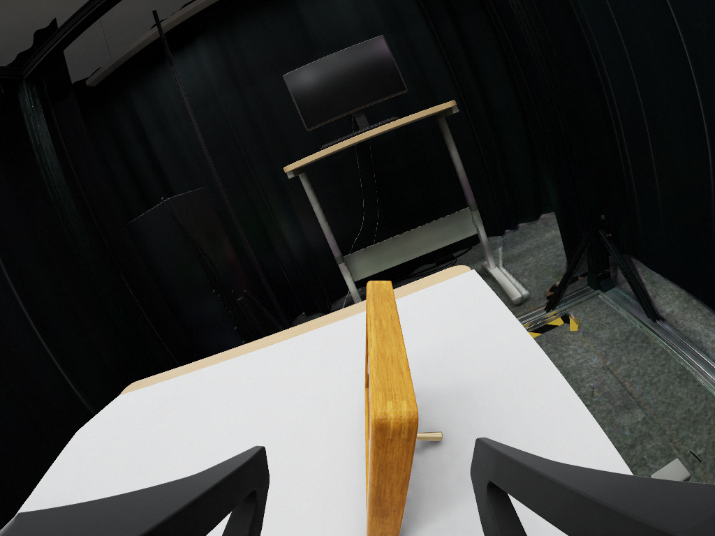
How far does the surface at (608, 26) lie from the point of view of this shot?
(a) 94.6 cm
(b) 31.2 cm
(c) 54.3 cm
a
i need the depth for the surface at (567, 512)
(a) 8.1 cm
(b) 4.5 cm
b
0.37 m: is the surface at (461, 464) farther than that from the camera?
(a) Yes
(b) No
b
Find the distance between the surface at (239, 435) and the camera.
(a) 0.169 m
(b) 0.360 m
b
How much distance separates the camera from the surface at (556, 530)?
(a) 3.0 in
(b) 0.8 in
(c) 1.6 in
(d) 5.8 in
d
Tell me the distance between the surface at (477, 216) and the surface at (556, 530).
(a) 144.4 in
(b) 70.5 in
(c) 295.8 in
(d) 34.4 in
b
